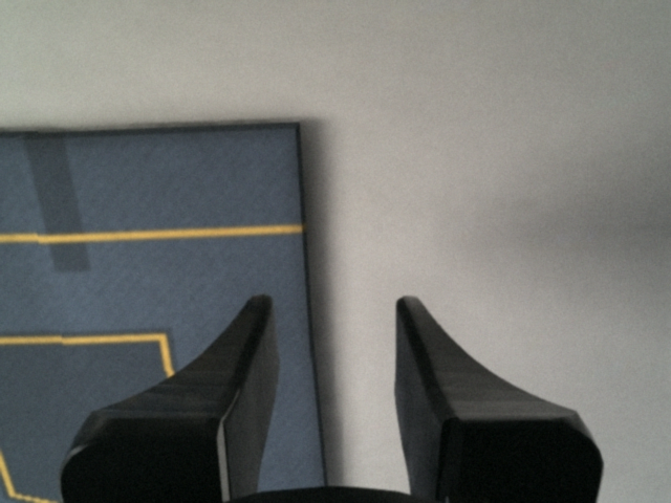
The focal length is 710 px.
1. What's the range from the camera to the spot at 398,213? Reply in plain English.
The spot at 398,213 appears at a camera distance of 8.0 in.
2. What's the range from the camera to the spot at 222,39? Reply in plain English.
The spot at 222,39 appears at a camera distance of 7.2 in.
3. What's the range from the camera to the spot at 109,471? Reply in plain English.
The spot at 109,471 appears at a camera distance of 4.0 in.
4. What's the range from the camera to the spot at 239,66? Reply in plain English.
The spot at 239,66 appears at a camera distance of 7.3 in.
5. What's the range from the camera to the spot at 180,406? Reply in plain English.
The spot at 180,406 appears at a camera distance of 4.4 in.
